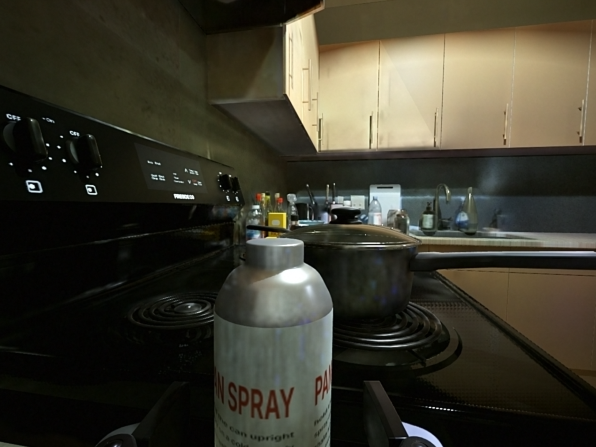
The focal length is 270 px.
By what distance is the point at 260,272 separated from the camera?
0.110 metres

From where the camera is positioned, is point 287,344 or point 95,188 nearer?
point 287,344

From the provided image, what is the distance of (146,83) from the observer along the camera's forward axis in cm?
70.7

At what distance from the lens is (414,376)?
244 millimetres

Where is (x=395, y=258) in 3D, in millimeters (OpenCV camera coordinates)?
(110, 40, 312)

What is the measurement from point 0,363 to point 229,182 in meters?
0.653

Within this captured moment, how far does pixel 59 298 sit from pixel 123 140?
0.274 metres

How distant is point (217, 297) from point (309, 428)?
0.206 feet

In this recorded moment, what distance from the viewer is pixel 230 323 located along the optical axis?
0.103 metres

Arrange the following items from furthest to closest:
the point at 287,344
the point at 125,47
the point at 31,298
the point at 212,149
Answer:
the point at 212,149 > the point at 125,47 > the point at 31,298 > the point at 287,344

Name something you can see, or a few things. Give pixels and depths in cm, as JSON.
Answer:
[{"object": "clear glass pot lid", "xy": [335, 231], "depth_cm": 33.5}]

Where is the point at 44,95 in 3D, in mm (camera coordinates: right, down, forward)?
(-433, -218, 469)

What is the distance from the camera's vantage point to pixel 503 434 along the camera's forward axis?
7.41 inches

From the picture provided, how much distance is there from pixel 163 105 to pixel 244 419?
86.3cm

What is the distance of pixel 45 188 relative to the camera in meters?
0.335

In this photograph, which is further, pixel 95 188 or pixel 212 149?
pixel 212 149

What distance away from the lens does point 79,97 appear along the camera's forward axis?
530mm

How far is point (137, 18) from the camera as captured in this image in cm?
67.2
